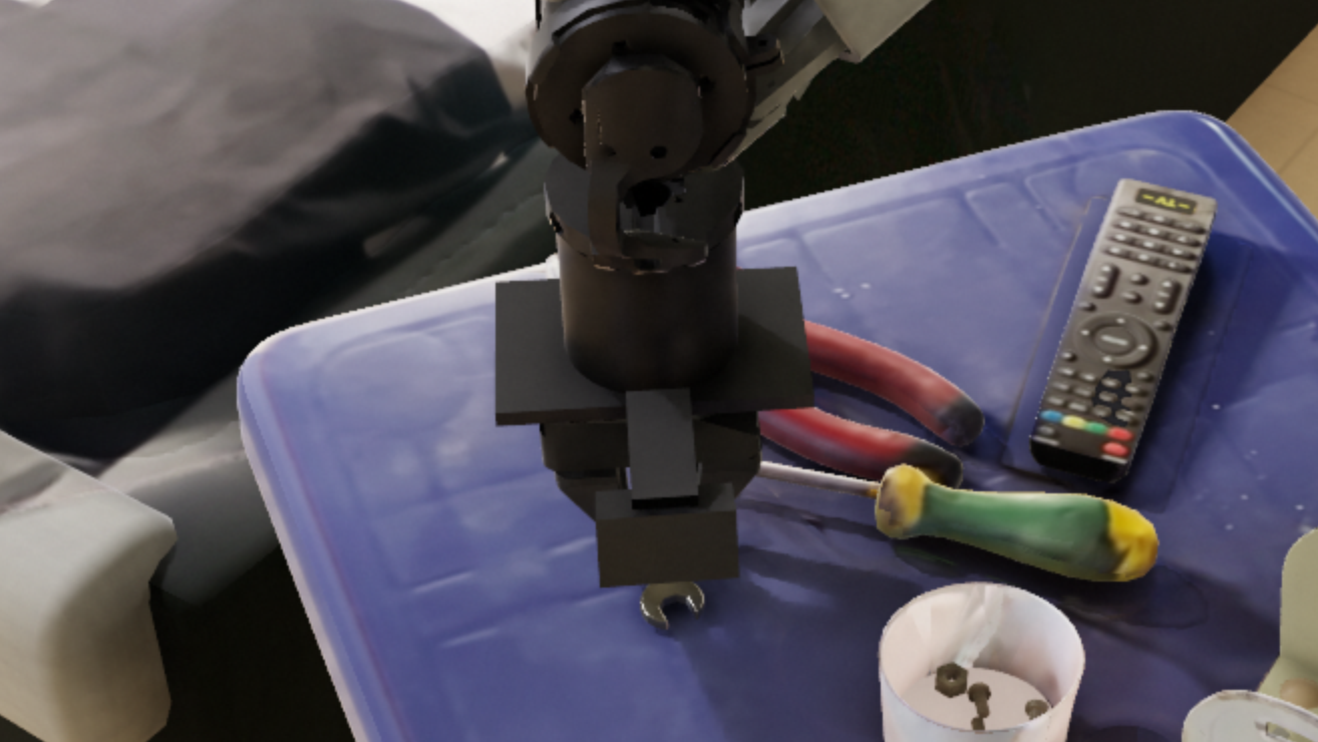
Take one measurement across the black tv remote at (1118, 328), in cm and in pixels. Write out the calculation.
True size ≈ 4.2 cm
Edges: (1071, 312), (1171, 346)
Size in the image = sqrt((1171 - 1071)^2 + (346 - 312)^2) = 106 px
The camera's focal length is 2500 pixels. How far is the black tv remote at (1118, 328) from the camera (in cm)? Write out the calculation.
Distance = focal length * true size / size in the image = 2500 * 4.2 / 106 = 99.1 cm
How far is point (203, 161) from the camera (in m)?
1.278
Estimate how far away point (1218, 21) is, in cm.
209.9
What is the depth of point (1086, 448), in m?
0.927
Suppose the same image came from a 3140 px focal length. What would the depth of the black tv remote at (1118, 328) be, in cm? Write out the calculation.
Distance = focal length * true size / size in the image = 3140 * 4.2 / 106 = 124.4 cm
